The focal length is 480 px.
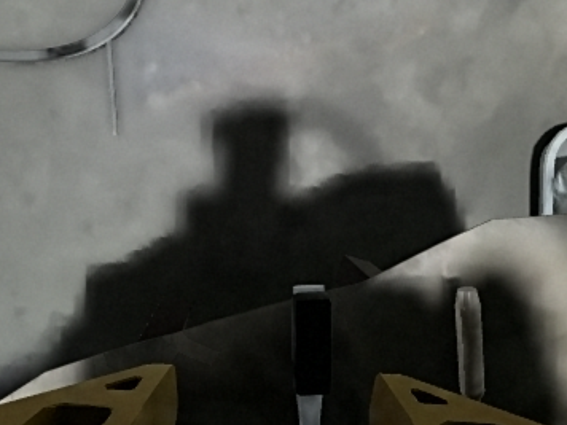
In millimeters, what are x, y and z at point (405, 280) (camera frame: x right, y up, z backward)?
(39, -23, -153)

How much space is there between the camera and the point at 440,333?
14.8 cm

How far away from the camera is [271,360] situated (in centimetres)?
14.5

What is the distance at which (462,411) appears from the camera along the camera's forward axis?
7.6 cm

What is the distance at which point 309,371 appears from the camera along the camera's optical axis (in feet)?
0.43

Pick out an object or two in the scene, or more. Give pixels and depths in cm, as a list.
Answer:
- small brush (314, 330): 13.0 cm
- thin curved strip (113, 26): 42.9 cm

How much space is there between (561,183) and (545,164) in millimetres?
25

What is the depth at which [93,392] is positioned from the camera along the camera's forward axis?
0.08 meters

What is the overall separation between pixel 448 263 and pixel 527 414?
0.06 m

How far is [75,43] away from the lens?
1.402 feet

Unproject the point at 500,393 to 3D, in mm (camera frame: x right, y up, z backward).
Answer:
(71, -61, -152)

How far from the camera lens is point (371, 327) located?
14.8 centimetres

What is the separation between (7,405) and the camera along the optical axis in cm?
7.0
